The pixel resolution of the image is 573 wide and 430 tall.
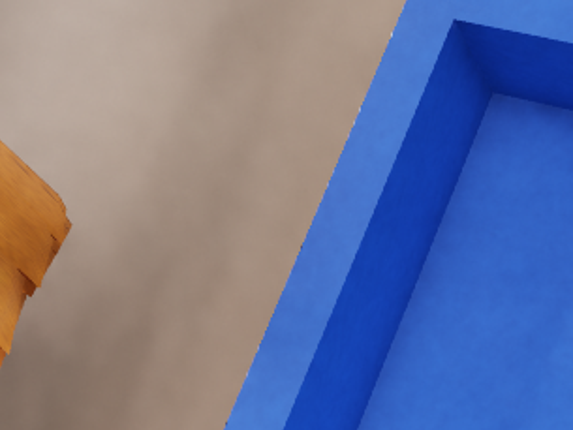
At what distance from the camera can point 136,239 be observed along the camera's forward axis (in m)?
0.65

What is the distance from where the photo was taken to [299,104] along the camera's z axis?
64.5 centimetres

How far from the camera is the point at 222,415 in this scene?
0.60m

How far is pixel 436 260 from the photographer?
23.12 inches

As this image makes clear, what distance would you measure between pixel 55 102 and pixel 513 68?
235 millimetres

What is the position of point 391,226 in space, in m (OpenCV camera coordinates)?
(0.040, 0.004, 0.551)

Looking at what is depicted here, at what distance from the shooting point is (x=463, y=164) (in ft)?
1.96

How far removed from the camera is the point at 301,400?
0.52 m

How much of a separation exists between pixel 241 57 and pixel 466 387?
0.643ft

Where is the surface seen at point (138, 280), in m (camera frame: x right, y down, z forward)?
(-0.066, 0.029, 0.641)

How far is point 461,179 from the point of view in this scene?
0.60 m

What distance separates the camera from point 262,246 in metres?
0.62

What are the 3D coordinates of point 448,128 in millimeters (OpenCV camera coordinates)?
(64, -34, 575)

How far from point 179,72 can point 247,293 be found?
0.12 meters

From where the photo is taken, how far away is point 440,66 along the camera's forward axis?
55.3cm

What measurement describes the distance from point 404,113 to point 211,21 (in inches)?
6.53

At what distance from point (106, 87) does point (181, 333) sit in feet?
0.45
